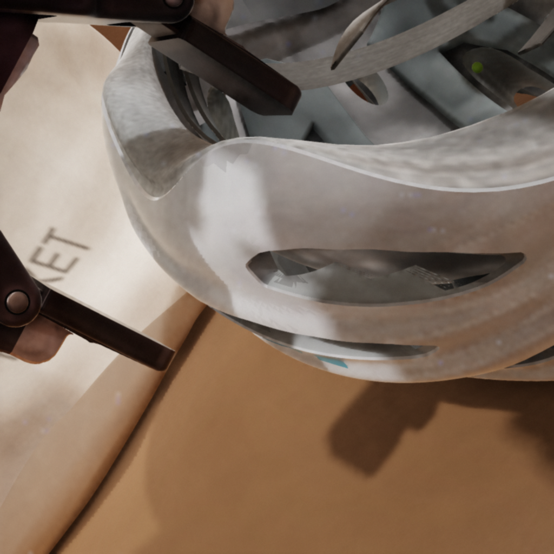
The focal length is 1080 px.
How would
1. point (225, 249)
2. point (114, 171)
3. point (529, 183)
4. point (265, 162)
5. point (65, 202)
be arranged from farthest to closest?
point (65, 202)
point (114, 171)
point (225, 249)
point (265, 162)
point (529, 183)

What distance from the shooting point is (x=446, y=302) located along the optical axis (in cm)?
24.5

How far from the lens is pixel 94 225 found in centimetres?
48.1

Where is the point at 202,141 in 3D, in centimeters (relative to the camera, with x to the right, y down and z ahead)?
(-2.0, -3.7, 29.6)

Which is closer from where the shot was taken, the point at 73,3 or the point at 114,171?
the point at 73,3

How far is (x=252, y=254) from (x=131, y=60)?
0.398ft

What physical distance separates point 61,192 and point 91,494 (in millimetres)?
131

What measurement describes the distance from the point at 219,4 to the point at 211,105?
0.139 m

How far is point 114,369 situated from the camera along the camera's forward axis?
456 millimetres

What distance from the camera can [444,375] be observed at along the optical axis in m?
0.271

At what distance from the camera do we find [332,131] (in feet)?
1.304

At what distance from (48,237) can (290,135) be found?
0.431 feet

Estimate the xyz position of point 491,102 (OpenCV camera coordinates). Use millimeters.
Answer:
(77, -63, 389)

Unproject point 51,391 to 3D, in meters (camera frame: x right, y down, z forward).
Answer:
(-0.091, 0.046, 0.437)

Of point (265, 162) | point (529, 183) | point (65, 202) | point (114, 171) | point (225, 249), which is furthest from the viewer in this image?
point (65, 202)

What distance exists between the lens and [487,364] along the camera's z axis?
26.1 centimetres

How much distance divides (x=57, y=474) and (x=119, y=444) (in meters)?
0.035

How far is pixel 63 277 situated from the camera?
0.462 metres

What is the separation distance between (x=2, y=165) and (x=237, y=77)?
0.218 metres

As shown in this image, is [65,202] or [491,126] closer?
[491,126]

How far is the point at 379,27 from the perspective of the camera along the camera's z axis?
1.365 ft

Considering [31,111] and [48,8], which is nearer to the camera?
[48,8]

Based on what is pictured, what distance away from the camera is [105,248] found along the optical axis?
18.92 inches
